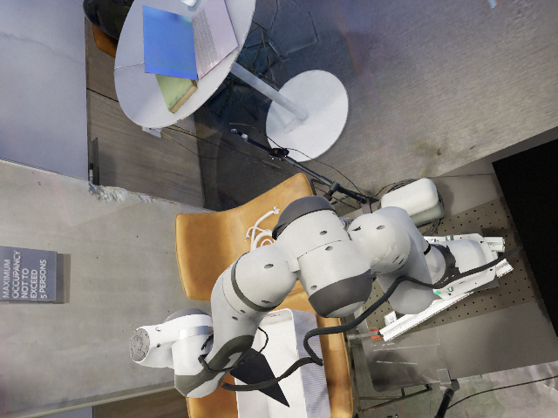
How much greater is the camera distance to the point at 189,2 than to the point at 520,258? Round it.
0.6 meters

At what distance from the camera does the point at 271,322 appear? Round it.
1.7 meters

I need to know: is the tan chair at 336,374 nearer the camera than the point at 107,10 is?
yep

